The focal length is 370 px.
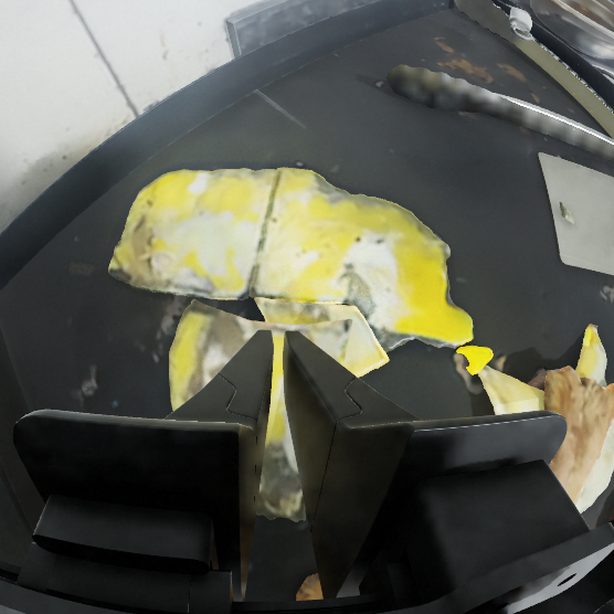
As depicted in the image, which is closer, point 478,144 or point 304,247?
point 304,247

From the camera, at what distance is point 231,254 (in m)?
0.236

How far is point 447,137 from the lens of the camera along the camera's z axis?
0.875ft

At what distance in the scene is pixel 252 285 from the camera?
230 mm

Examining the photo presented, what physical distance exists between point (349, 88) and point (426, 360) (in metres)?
0.236

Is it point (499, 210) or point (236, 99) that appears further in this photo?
point (236, 99)

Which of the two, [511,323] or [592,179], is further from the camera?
[592,179]

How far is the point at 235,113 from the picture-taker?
11.07 inches

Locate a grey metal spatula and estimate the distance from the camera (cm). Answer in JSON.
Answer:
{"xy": [585, 216], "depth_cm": 24.2}

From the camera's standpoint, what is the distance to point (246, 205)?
24.7 cm

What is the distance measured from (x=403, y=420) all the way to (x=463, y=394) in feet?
0.557

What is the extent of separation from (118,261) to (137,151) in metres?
0.093

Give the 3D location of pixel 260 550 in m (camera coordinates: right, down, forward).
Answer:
(-0.025, 0.143, 0.184)

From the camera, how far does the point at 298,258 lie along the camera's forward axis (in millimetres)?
233

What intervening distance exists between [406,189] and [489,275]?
0.083 metres

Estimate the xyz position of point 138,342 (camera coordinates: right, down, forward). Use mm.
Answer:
(-110, 23, 224)

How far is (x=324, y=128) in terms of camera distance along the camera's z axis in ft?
0.890

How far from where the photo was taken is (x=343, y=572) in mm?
54
